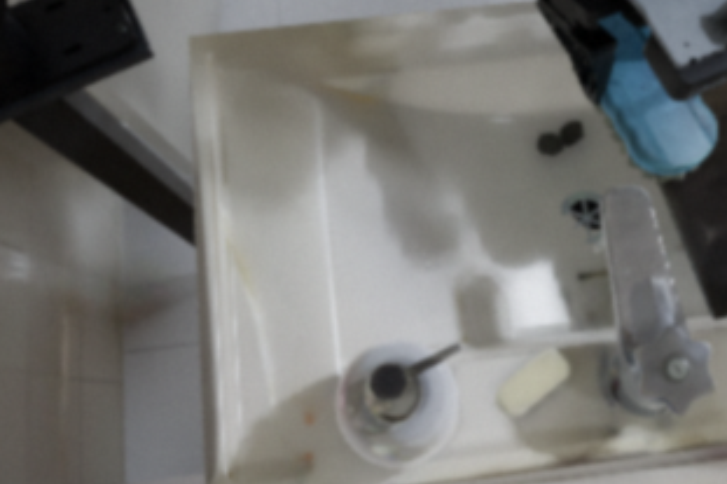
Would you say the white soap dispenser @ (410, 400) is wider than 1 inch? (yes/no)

yes

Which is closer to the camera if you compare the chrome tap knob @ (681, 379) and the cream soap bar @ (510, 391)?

the chrome tap knob

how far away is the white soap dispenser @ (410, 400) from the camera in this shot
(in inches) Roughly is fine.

roughly 18 inches

